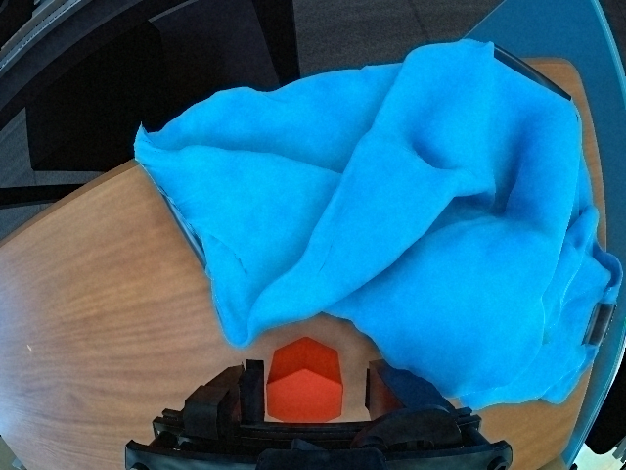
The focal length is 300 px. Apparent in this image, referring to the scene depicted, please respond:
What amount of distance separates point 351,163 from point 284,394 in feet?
0.295

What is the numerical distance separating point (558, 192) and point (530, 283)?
37mm

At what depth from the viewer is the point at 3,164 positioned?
0.772 m

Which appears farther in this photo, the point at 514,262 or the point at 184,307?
the point at 184,307

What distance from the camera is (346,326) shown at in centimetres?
13.0

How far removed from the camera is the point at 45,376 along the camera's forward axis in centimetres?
14.0

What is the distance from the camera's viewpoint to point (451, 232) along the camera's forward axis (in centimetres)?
9.2

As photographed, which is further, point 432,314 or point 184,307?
point 184,307

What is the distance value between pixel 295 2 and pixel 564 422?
3.506 ft

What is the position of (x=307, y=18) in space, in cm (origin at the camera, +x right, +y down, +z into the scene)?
(-1.6, -64.7, 72.2)

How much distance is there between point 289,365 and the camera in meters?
0.111

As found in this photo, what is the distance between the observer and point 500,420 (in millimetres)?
144

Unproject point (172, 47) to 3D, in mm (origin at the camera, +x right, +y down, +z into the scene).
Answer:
(-362, -482, 598)

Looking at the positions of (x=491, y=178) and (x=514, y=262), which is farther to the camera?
(x=491, y=178)

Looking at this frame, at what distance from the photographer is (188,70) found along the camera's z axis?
61.1 centimetres

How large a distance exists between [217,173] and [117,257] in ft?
0.246

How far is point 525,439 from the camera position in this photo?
150 millimetres
